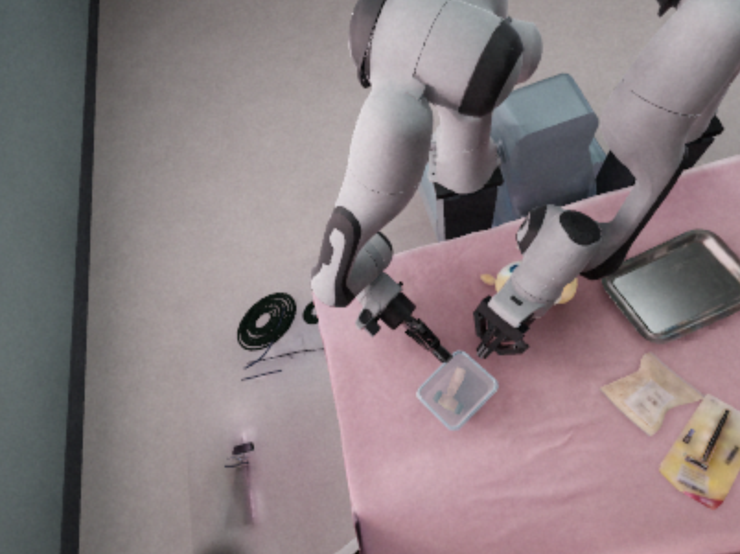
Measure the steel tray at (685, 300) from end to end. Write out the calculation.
True size ≈ 25.7 cm
Endpoints: (624, 313), (739, 258)
Size in pixels = √((739 − 624)² + (313 − 258)²) = 127 px
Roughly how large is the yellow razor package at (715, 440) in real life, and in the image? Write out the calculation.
True size ≈ 19.0 cm
Endpoints: (685, 494), (734, 408)
Size in pixels = √((734 − 685)² + (494 − 408)²) = 99 px
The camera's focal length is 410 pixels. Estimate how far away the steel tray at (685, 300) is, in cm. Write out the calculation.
Depth = focal length × true size ÷ size in pixels = 410 × 25.7 ÷ 127 = 83.0 cm
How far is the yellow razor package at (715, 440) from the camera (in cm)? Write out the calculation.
Depth = focal length × true size ÷ size in pixels = 410 × 19.0 ÷ 99 = 78.7 cm
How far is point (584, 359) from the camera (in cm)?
86.1
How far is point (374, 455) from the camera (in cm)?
88.9
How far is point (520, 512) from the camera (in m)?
0.789
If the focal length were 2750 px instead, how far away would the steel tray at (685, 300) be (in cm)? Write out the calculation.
Depth = focal length × true size ÷ size in pixels = 2750 × 25.7 ÷ 127 = 556.5 cm
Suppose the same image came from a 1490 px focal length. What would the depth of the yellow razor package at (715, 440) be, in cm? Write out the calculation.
Depth = focal length × true size ÷ size in pixels = 1490 × 19.0 ÷ 99 = 286.0 cm
